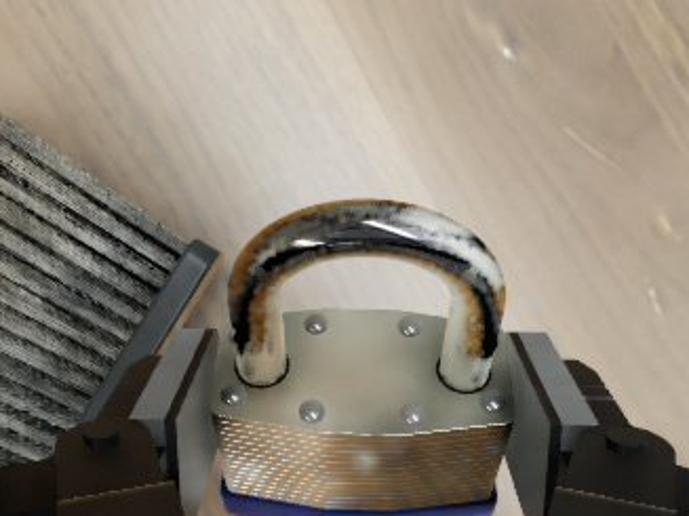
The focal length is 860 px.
Operator: How long would a straight line from the surface at (232,258) to the metal padlock at (333,445) be? Use cm.
Robot: 13.3
Operator: does the metal padlock at (333,445) exceed 30 cm in distance from the camera
Robot: nope
Operator: Taking depth into account, what's the distance between the surface at (331,441) and the grey hand brush at (43,329)? Use cm.
Robot: 13.2
Operator: From where this photo was taken, how far away is the surface at (38,298)? Use cm.
Robot: 24.3
Operator: How much distance separates the camera from the grey hand brush at (43,329)? Use cm.
Robot: 24.2
Operator: Order the surface at (331,441) and the surface at (550,329) by distance to the camera: which is closest?
Robot: surface at (331,441)
Operator: Determine the distance from the surface at (258,192) to the surface at (279,3). Use cm.
Robot: 5.9
